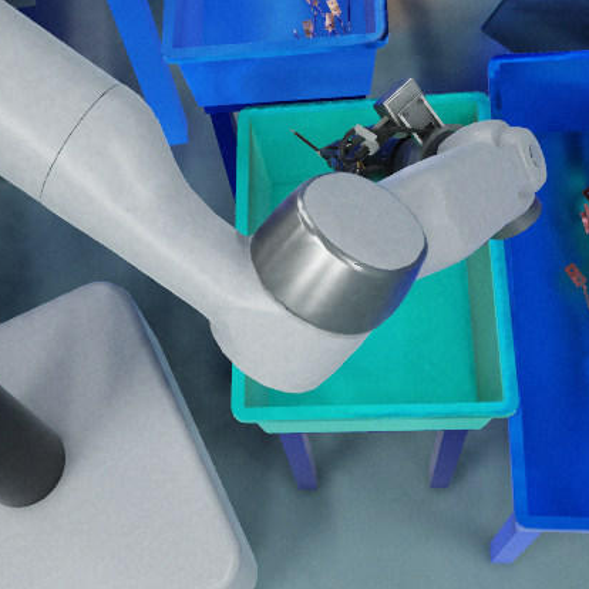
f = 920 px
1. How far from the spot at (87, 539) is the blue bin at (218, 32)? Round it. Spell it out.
Seventy-eight centimetres
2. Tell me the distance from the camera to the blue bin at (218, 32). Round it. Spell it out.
One hundred forty-three centimetres
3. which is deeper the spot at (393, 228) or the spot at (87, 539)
The spot at (87, 539)
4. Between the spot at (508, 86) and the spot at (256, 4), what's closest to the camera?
The spot at (508, 86)
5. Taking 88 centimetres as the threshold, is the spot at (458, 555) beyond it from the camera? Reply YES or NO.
YES
